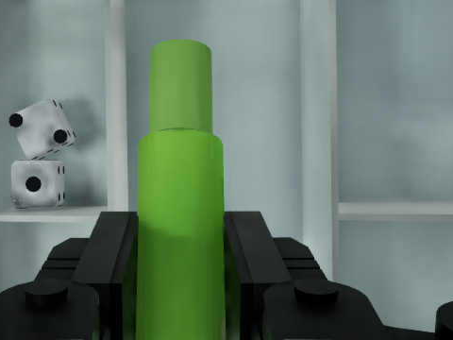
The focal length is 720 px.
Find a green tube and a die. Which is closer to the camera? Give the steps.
Green tube: pixel (188, 156), depth ≈ 11.7 cm
Die: pixel (35, 122), depth ≈ 19.7 cm
Comparison: 11.7 < 19.7
Answer: green tube
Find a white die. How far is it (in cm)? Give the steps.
Location: (39, 180)
Edges: (11, 184), (64, 182)
Span in the image = √((64 − 11)² + (184 − 182)²) = 53 px
True span ≈ 1.5 cm
Depth = focal length × true span ÷ span in the image = 720 × 1.5 ÷ 53 = 20.4 cm
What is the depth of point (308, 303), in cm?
8.1
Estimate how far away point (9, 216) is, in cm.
17.8
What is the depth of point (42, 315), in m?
0.078
